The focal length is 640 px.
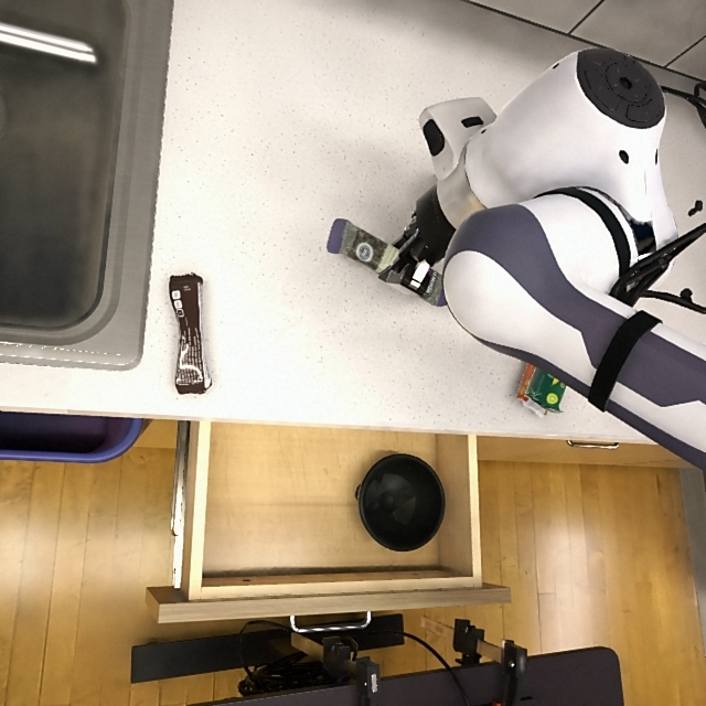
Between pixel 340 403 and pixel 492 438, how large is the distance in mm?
512

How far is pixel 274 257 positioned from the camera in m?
0.735

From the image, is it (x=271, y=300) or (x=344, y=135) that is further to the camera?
(x=344, y=135)

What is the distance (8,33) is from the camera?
2.595 feet

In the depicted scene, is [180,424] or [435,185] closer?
[435,185]

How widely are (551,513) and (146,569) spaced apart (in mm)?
1097

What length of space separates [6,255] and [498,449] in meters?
0.998

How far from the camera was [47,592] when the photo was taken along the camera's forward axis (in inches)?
51.65

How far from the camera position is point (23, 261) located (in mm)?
750

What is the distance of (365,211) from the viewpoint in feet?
2.608

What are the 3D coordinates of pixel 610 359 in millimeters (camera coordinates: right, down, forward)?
(148, 3, 368)

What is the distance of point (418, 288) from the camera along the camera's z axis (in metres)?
0.633

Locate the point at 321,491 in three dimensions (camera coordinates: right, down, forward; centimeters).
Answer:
(-4.2, 18.5, 85.5)

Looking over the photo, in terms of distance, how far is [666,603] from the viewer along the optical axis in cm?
190.3

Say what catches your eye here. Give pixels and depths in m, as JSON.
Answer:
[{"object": "black bowl", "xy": [386, 502], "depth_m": 0.879}, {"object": "brown snack bar", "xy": [191, 292], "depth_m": 0.662}, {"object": "purple snack bar", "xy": [359, 248], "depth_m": 0.715}]

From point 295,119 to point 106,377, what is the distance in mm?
386

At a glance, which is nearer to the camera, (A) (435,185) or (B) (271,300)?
(A) (435,185)

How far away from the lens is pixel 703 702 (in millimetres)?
1876
